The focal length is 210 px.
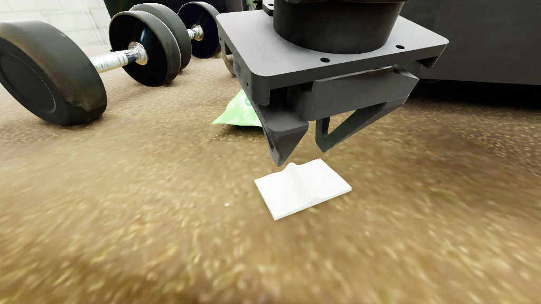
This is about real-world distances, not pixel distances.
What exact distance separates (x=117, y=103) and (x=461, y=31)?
56.2 centimetres

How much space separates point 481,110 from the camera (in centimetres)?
30.2

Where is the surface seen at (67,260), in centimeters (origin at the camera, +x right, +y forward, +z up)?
(-14.9, 15.5, -8.0)

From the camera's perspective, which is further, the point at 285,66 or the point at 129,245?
the point at 129,245

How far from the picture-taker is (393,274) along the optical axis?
0.133 meters

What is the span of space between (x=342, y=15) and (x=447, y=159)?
0.220m

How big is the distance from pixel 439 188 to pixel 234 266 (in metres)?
0.185

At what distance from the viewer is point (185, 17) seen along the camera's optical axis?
0.689 m

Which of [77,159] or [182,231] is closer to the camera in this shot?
[182,231]

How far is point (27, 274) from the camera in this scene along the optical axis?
14.9 cm

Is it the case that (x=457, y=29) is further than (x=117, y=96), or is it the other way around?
(x=117, y=96)

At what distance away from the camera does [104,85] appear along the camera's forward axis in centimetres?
54.4

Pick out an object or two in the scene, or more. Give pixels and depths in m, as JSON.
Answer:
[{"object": "black dumbbell", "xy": [54, 95], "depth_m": 0.301}, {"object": "white rectangular sheet", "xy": [281, 198], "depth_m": 0.187}]

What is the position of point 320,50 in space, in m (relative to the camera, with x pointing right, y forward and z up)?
(0.021, 0.089, 0.043)

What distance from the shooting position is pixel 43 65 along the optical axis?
0.275 meters

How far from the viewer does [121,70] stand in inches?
26.61

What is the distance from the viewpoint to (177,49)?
0.469m

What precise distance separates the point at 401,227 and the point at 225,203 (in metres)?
0.143
